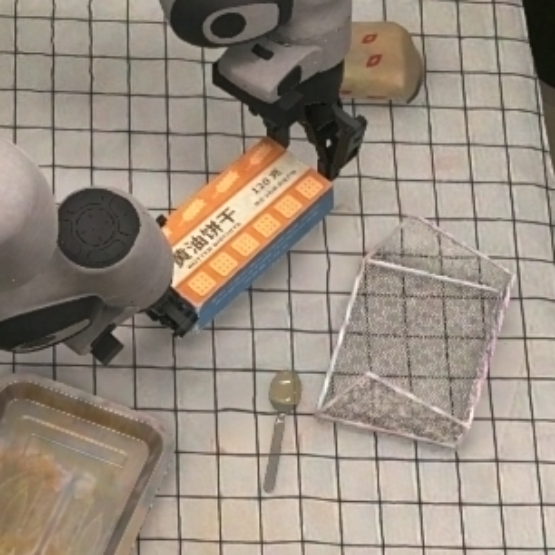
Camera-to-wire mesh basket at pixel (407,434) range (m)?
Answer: roughly 3.00 m
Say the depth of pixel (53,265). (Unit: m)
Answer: roughly 2.65 m
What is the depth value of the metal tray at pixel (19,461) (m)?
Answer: roughly 2.94 m
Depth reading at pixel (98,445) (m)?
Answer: roughly 2.96 m
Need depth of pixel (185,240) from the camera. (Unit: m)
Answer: roughly 3.00 m
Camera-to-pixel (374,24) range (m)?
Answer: roughly 3.26 m
